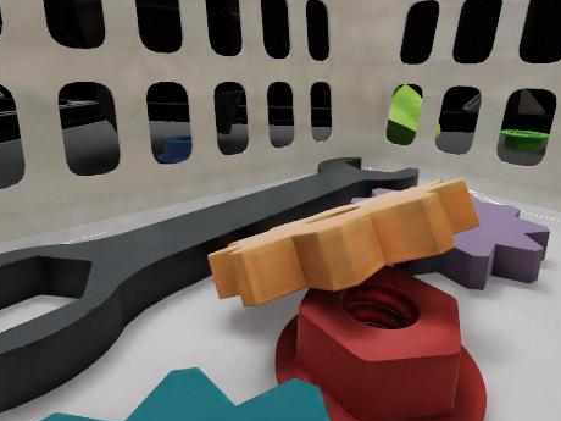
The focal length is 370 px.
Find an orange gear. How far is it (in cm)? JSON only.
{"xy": [334, 248], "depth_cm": 5.1}
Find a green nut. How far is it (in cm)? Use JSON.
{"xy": [526, 143], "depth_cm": 28.1}
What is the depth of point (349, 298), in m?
0.063
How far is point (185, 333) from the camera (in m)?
0.070
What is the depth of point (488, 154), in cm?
14.5
